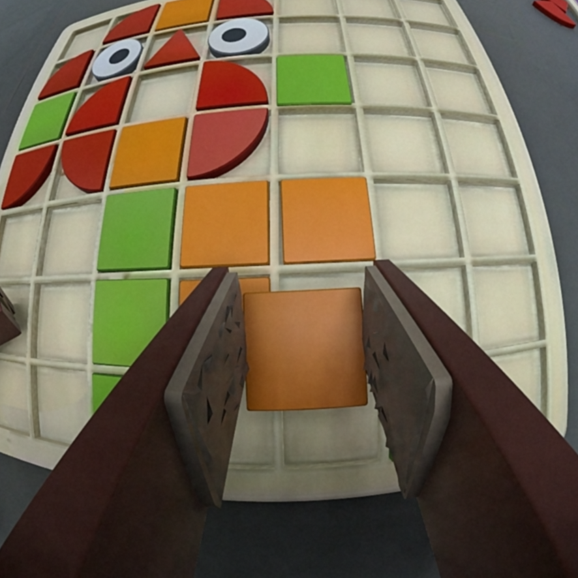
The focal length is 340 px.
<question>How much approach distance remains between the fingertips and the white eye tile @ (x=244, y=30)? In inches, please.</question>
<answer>That'd be 3.0 in.</answer>
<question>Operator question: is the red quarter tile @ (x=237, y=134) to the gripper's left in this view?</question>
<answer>Yes.</answer>
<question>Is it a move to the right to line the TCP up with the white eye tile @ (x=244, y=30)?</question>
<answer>No.</answer>
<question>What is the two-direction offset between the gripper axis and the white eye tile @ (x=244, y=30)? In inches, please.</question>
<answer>Move 0.9 in left and 3.5 in up.</answer>
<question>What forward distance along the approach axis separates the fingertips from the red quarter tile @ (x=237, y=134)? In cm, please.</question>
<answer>4.7 cm in the pointing direction.</answer>
